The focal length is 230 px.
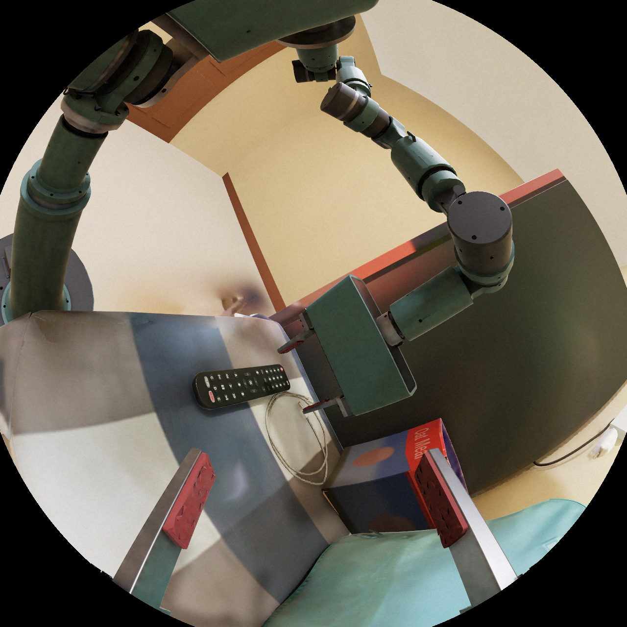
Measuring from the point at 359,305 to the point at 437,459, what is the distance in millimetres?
194

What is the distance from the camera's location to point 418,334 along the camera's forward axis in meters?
0.225

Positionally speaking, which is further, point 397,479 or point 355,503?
point 355,503

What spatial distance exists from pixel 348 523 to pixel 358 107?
0.724 m

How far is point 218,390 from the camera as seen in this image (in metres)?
0.277

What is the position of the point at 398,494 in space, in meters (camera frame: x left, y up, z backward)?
(-0.140, -0.298, -0.278)

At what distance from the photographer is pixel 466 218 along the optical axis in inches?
5.34

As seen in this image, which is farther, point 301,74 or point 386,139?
point 301,74

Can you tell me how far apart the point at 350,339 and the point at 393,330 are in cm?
4.9

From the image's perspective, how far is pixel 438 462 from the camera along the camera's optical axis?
6.7 centimetres

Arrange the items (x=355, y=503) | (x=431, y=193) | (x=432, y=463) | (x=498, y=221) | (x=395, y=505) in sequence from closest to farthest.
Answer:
(x=432, y=463), (x=498, y=221), (x=431, y=193), (x=395, y=505), (x=355, y=503)

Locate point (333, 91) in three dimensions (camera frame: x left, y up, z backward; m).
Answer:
(-0.030, 0.331, -0.231)

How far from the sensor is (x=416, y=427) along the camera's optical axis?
1.405 feet

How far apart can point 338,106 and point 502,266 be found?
303mm

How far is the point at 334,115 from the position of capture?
0.260 meters

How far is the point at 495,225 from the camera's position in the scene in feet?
0.389

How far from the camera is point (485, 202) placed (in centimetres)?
12.6
